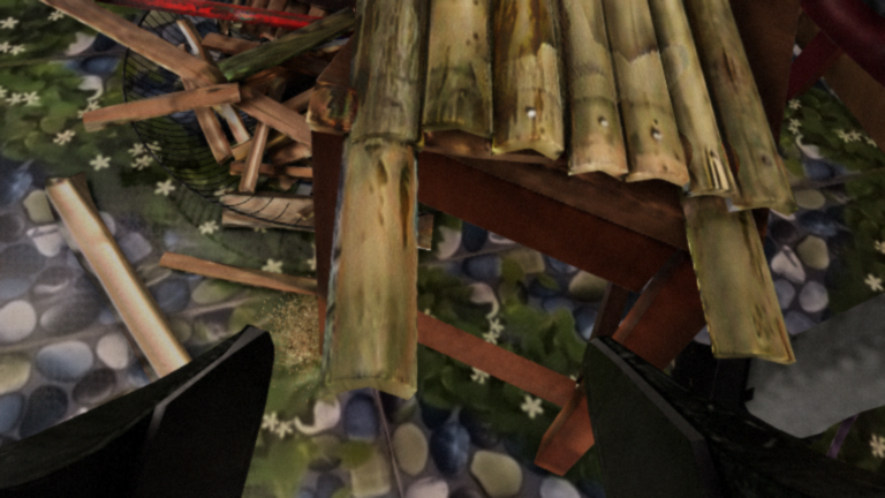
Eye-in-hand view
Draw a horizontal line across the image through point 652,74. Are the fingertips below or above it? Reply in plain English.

In the image, the fingertips are below point 652,74.

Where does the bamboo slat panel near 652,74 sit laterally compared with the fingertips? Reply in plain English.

The lateral move that lines the hand up with the bamboo slat panel near 652,74 is 100 millimeters to the right.

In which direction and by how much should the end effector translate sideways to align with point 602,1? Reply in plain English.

To be in line with point 602,1, the fingertips should slide 85 millimeters to the right.

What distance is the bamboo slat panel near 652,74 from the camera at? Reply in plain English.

The depth at the bamboo slat panel near 652,74 is 270 millimeters.

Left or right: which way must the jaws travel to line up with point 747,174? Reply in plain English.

Aligning the TCP with point 747,174 requires a shift to the right.

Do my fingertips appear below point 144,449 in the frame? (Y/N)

N.

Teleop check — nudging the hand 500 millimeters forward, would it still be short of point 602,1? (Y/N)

N

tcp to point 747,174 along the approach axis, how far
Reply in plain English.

The axial distance from the jaws to point 747,174 is 112 millimeters.

